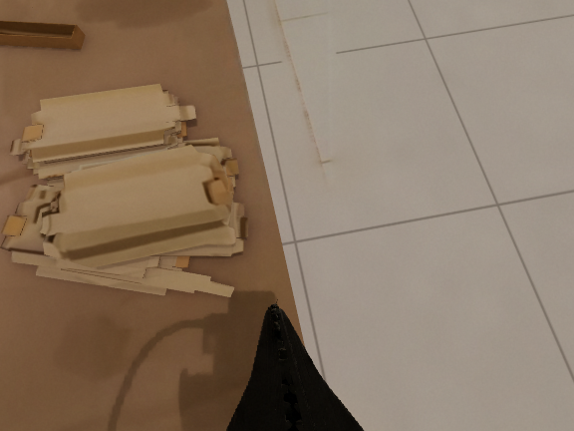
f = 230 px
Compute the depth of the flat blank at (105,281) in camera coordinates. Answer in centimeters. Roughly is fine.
About 21 centimeters.
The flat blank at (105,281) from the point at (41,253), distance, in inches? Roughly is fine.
About 3 inches.
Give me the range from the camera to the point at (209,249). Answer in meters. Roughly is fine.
About 0.22 meters.
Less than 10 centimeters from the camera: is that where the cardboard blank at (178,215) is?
Nope.
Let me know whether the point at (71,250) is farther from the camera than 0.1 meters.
Yep.
